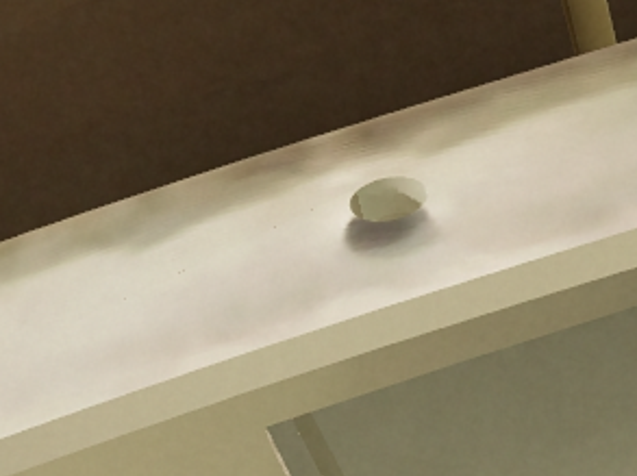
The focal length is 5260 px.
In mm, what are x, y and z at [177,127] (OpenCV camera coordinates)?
(-28, -22, 1053)

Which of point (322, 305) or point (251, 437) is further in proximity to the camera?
point (251, 437)

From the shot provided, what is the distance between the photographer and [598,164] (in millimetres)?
728

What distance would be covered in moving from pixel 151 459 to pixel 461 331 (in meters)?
0.049

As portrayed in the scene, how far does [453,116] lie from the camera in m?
0.746

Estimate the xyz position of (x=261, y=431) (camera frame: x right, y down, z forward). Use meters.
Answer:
(-0.008, 0.028, 0.771)

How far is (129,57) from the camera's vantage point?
104.1 centimetres

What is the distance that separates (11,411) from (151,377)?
0.063ft

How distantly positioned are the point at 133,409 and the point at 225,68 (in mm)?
348

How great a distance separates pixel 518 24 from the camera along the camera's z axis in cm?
106.4

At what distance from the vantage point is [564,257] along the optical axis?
0.712 m

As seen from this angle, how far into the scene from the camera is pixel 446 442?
761mm

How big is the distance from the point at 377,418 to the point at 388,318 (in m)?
0.060

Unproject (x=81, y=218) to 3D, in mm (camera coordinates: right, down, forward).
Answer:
(-33, -3, 744)

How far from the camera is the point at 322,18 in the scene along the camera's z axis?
105.0cm

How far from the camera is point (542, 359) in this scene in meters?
0.772

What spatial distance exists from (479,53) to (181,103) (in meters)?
0.062

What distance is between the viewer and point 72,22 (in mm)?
1033

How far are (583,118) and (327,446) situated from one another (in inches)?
2.54
